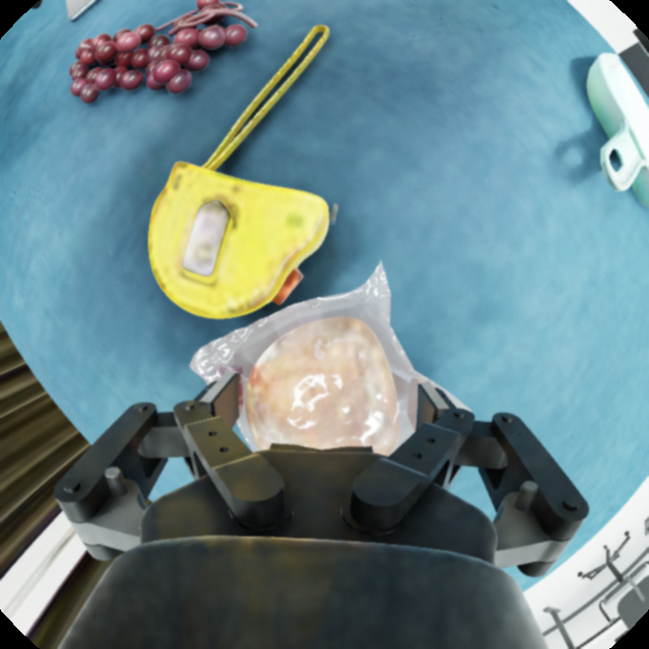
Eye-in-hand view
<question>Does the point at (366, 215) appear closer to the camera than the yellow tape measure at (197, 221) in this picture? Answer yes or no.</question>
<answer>no</answer>
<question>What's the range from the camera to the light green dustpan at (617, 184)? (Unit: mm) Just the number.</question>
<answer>94</answer>
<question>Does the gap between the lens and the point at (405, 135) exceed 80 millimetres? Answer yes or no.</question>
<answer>yes</answer>
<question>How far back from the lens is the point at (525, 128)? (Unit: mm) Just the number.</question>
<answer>127</answer>
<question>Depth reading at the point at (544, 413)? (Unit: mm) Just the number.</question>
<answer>163</answer>
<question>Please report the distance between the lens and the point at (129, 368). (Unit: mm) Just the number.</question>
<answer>162</answer>
